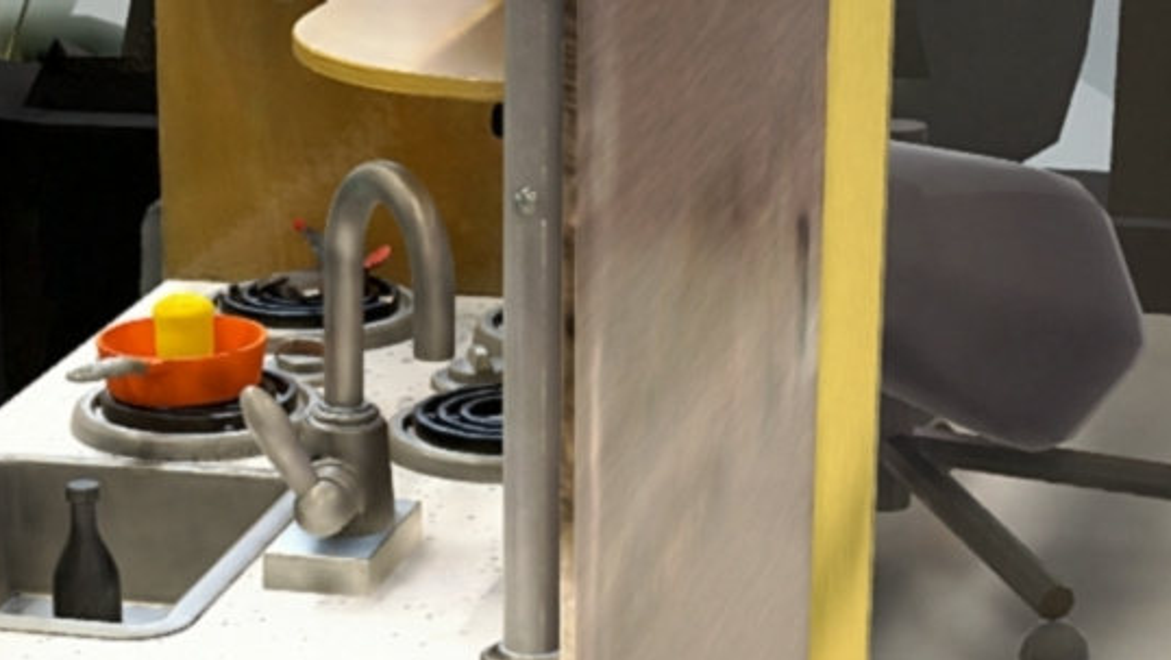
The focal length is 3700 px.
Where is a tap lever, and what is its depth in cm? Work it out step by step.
Pixel: (318, 517)
Opposite edges: (271, 396), (341, 528)
Span in the image = sqrt((341 - 271)^2 + (528 - 396)^2) = 149 px
Actual span: about 6.6 cm
Distance = focal length * actual span / span in the image = 3700 * 6.6 / 149 = 163.9 cm
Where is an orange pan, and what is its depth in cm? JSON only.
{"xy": [129, 380], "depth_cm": 188.4}
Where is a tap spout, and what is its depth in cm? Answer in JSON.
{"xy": [423, 216], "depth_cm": 157.7}
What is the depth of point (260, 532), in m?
1.742
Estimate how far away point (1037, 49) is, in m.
3.314
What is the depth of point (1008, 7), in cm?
331.4
